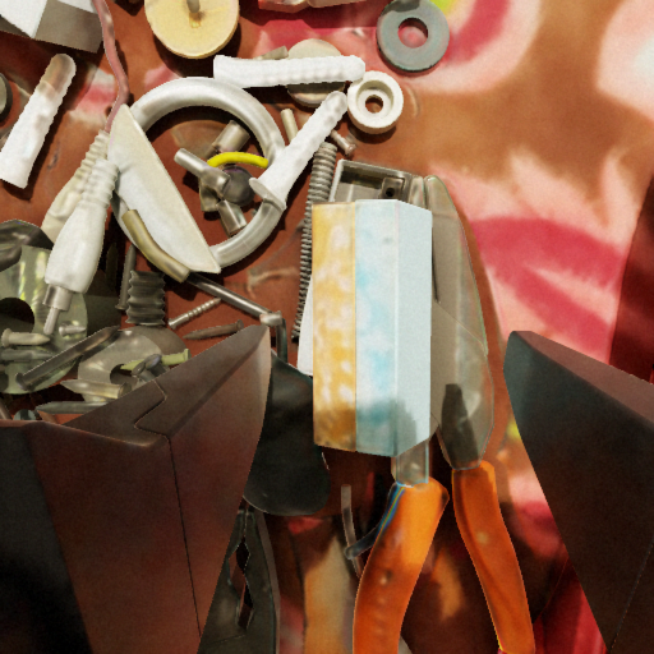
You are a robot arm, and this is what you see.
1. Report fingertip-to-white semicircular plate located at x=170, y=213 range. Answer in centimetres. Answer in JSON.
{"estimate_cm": 7.9}
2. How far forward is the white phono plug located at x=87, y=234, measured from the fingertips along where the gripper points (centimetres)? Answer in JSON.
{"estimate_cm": 3.5}
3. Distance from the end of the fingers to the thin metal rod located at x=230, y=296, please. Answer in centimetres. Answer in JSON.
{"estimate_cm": 6.6}
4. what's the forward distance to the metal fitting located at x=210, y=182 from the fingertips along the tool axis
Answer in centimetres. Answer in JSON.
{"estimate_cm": 5.3}
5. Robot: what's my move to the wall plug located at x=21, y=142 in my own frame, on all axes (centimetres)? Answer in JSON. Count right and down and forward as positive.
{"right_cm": -10.5, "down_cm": -3.6, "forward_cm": 6.0}
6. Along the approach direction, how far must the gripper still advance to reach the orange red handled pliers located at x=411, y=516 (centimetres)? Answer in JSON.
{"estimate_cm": 1.7}
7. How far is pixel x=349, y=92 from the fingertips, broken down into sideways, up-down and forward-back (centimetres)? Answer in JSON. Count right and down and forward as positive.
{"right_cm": -0.9, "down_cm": -4.9, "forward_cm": 6.8}
